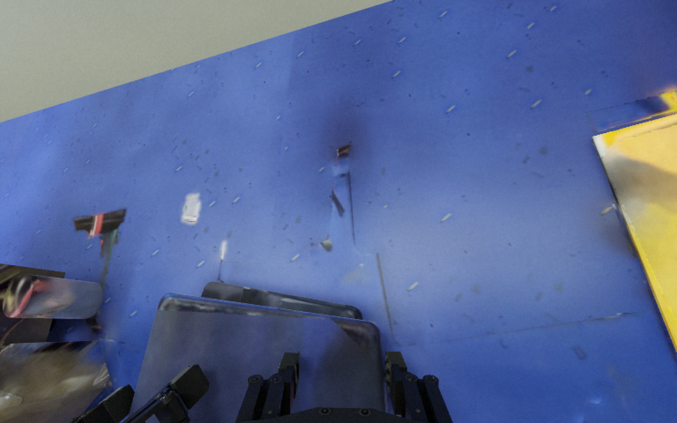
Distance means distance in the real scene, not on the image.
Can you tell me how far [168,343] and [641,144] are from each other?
0.34 meters

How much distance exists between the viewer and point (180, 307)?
239 mm

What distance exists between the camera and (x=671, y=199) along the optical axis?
0.629 ft

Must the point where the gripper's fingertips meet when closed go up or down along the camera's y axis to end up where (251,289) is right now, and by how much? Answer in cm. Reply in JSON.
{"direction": "up", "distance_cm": 2.7}

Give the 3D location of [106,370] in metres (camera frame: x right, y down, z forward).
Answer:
(-0.209, 0.143, 0.290)

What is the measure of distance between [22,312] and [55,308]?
0.071 feet

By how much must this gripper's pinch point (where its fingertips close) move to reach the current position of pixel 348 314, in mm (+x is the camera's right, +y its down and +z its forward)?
(5, -18, 36)

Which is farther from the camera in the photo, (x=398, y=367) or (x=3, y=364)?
(x=3, y=364)

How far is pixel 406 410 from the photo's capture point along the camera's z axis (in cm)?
14.7

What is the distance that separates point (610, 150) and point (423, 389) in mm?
194

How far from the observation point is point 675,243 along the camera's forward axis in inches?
7.27

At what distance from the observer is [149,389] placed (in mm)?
225

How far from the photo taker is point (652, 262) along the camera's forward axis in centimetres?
18.5

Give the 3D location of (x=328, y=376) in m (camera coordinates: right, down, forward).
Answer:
(-0.006, 0.098, 0.192)

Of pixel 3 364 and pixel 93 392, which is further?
pixel 93 392

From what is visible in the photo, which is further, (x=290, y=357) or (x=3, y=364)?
(x=3, y=364)

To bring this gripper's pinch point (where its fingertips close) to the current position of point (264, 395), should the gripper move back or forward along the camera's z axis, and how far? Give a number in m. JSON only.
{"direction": "back", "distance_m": 0.032}

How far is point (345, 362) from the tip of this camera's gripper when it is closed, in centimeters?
0.3

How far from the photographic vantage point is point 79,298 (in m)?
0.30

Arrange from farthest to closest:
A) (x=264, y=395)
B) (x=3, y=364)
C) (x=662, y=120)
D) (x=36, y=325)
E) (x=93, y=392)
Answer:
(x=36, y=325) → (x=93, y=392) → (x=3, y=364) → (x=662, y=120) → (x=264, y=395)

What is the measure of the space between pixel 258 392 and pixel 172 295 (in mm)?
131

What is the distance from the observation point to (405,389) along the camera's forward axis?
0.15m

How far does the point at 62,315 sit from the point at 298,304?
0.754ft

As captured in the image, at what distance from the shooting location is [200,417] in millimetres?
208

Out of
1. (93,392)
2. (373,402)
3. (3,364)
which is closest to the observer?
(373,402)

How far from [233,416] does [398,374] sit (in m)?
0.11

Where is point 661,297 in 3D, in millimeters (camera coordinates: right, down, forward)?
(179, 48, 179)
